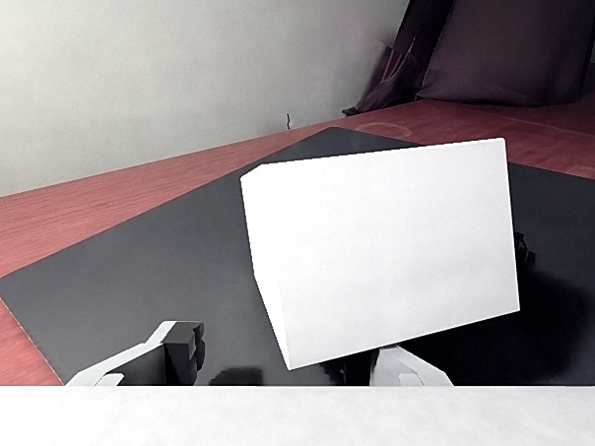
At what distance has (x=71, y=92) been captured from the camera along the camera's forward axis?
0.310 m

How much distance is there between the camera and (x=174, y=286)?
197mm

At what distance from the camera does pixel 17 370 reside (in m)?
0.156

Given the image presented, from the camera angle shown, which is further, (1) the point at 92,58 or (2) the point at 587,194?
(1) the point at 92,58

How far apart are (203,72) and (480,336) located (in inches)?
14.70

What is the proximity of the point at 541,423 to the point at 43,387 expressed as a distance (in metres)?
0.109

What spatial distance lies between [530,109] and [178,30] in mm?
563

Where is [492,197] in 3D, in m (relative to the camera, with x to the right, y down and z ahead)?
(0.067, -0.009, 0.110)

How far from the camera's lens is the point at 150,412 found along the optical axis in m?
0.070

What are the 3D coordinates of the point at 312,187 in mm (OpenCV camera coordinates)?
(5, -11, 95)

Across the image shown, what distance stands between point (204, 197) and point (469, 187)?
0.751ft

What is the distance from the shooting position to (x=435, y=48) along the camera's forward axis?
0.584 metres

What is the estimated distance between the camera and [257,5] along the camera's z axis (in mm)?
374

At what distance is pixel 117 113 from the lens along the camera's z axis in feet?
1.121

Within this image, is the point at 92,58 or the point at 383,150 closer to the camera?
the point at 92,58

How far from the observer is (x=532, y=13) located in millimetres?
512

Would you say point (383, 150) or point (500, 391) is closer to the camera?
point (500, 391)
